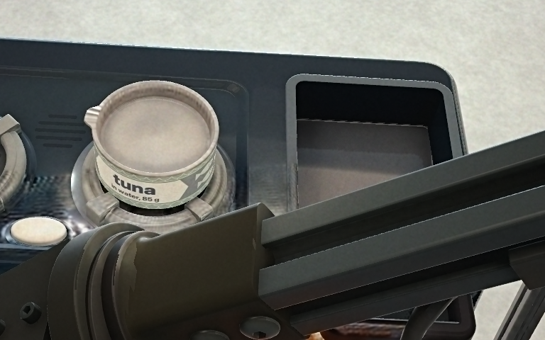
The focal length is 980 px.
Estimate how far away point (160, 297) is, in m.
0.218
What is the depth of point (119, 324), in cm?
21.7
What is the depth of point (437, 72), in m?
0.619
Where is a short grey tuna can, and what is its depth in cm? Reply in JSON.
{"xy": [157, 145], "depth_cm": 52.3}
